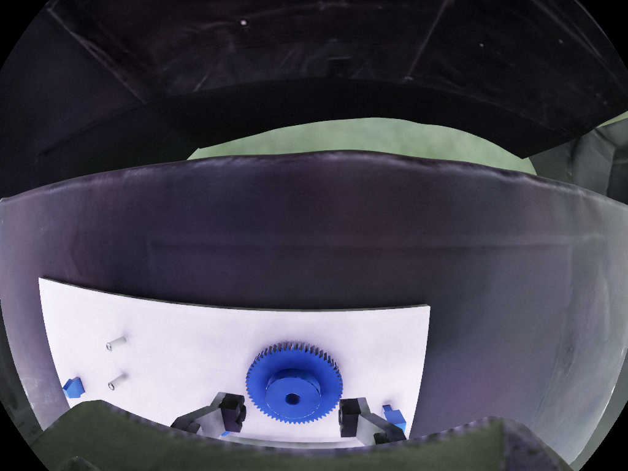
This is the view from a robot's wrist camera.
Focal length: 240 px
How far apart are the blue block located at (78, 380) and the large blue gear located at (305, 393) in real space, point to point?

24.8 cm

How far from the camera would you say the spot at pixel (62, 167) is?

40.4 cm

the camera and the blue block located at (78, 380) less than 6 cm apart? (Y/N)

N

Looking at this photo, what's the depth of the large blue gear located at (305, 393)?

12.2 cm

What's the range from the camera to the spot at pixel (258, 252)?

15.1 cm

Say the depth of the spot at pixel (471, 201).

15.1 cm

